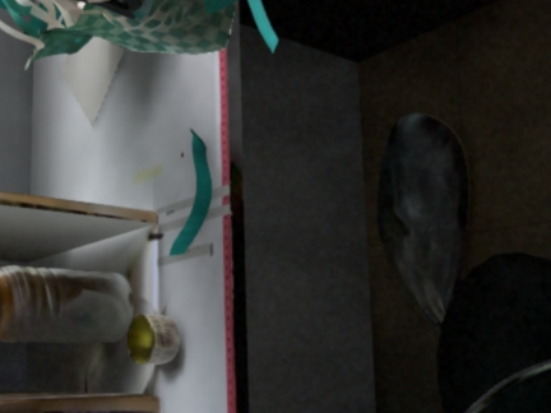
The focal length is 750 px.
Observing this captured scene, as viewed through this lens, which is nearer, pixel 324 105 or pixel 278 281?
pixel 278 281

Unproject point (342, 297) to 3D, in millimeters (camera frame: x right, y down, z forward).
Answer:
(138, 188, 1555)

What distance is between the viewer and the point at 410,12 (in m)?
1.491

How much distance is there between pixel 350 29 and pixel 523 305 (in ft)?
2.236

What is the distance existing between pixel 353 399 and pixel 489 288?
462 millimetres

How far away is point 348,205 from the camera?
1.618m

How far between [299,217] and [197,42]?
0.825 meters

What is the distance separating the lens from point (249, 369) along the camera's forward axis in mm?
1361

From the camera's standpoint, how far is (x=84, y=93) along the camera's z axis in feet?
3.372

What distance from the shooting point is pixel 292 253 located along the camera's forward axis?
1.485 metres

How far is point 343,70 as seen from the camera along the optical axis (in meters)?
1.686

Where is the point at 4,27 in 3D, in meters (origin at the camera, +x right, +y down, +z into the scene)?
(-0.262, -0.173, 0.720)

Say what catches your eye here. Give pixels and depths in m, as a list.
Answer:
- cup [158, 334]: 0.771 m
- translucent jar [24, 315]: 0.778 m

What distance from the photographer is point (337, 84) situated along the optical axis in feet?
5.457

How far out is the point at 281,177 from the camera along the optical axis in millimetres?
1501

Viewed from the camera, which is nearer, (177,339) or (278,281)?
(177,339)

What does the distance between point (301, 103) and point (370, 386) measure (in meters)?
0.605

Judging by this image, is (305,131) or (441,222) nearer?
(441,222)
